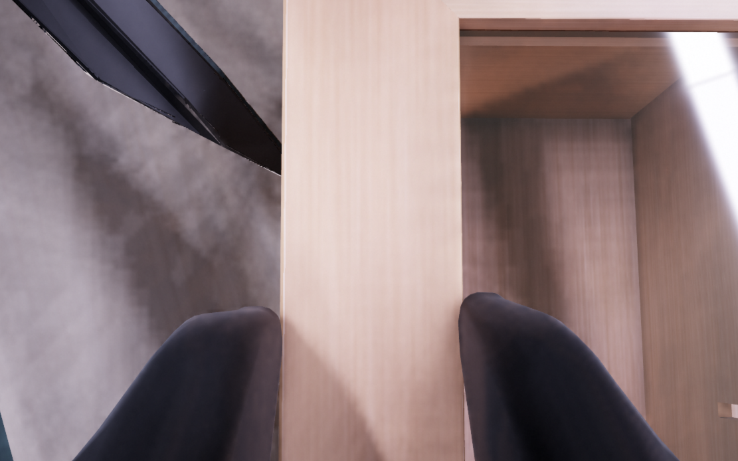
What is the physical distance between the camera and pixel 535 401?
68 mm

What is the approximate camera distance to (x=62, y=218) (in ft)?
0.638

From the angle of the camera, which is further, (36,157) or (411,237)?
(36,157)

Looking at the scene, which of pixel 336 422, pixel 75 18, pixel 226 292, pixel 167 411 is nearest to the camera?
pixel 167 411

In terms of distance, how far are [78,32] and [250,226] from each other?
0.247ft

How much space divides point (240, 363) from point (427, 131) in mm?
44

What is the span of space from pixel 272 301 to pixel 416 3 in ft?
0.341

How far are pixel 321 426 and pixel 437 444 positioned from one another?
0.015m

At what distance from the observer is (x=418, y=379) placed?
0.328 feet

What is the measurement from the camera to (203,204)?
0.643 ft

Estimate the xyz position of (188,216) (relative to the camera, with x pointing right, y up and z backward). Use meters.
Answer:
(-0.045, 0.003, -0.195)

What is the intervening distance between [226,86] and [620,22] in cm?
6.6

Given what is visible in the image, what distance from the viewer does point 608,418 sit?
6.5 cm

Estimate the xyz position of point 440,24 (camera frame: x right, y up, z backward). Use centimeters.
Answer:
(0.9, 2.8, -10.5)

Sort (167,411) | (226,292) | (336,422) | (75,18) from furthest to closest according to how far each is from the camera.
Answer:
1. (226,292)
2. (75,18)
3. (336,422)
4. (167,411)

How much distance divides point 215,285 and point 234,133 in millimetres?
61

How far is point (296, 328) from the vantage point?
0.329ft

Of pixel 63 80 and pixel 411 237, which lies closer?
pixel 411 237

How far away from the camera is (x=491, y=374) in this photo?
80mm

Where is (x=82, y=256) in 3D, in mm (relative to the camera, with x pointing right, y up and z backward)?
(-71, -6, -193)

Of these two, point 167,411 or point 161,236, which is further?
point 161,236

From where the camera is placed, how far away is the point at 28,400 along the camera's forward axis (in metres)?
0.188

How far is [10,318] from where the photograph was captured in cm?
19.0
